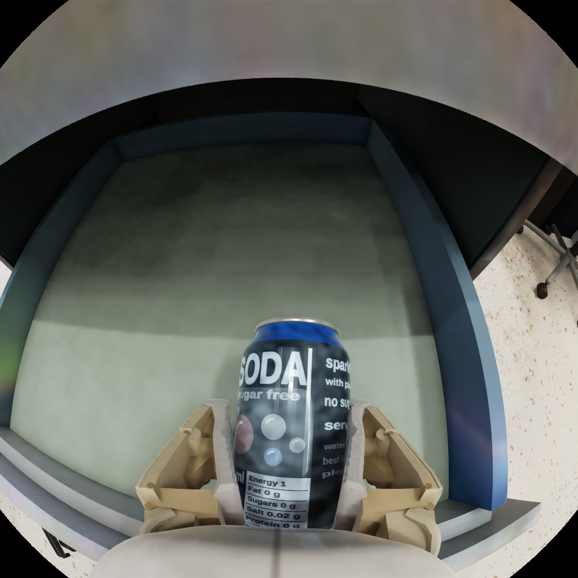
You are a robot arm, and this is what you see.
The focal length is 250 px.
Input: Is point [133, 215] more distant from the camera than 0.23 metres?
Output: Yes
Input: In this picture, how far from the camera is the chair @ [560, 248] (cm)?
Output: 64.4 centimetres
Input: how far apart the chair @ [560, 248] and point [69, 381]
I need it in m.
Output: 1.577 metres
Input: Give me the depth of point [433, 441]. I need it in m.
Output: 0.165 metres
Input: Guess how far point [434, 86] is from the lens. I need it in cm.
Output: 6.4 centimetres
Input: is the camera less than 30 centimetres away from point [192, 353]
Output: Yes
